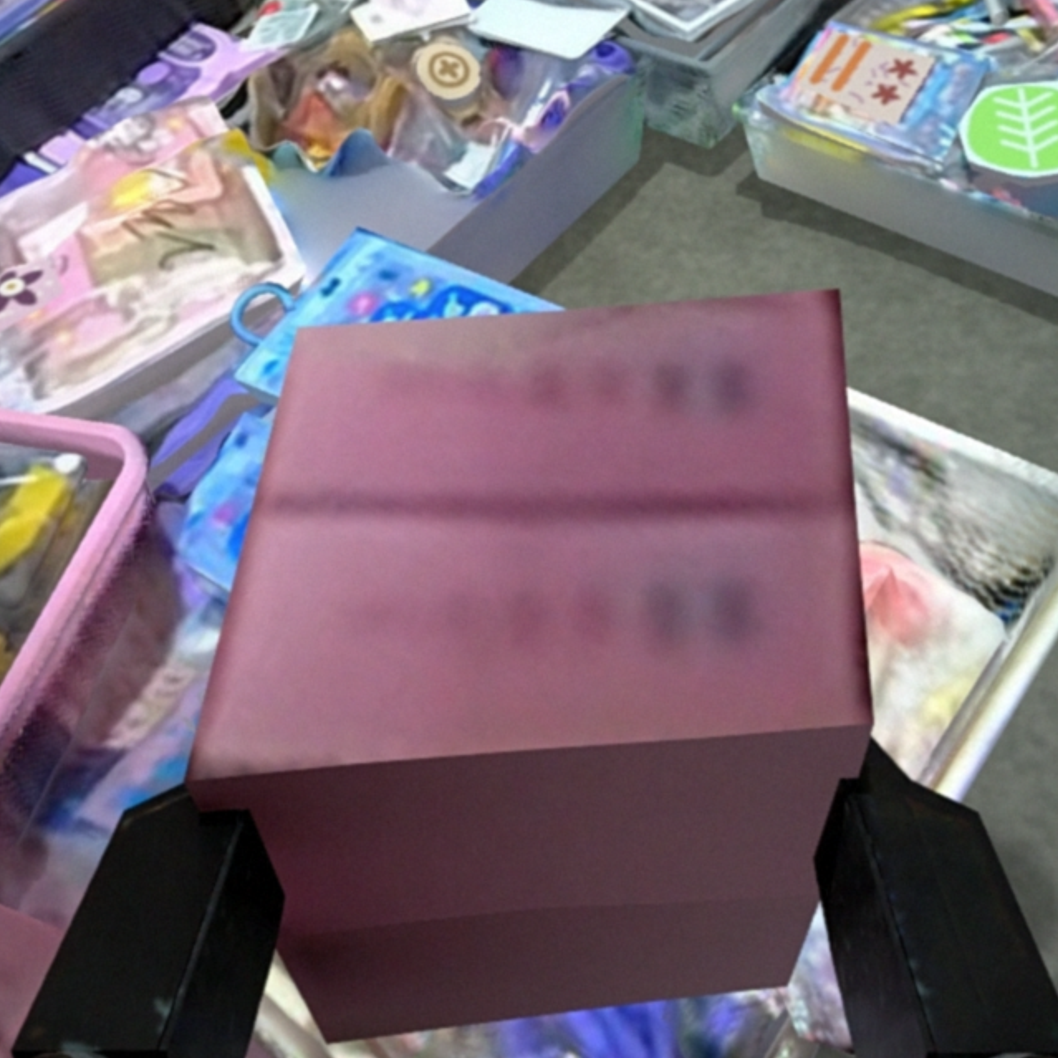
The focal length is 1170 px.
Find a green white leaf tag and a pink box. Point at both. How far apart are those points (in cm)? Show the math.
Green white leaf tag: pixel (1042, 128), depth ~ 65.7 cm
Pink box: pixel (535, 706), depth ~ 11.2 cm
Difference across the image ~ 34.8 cm
Depth difference = 65.7 - 11.2 = 54.5 cm
Straight-line distance = sqrt(difference across the image**2 + depth difference**2) = sqrt(34.8**2 + 54.5**2) = 64.7 cm
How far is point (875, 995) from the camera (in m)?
0.104
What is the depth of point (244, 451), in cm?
52.7
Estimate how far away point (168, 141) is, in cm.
69.2
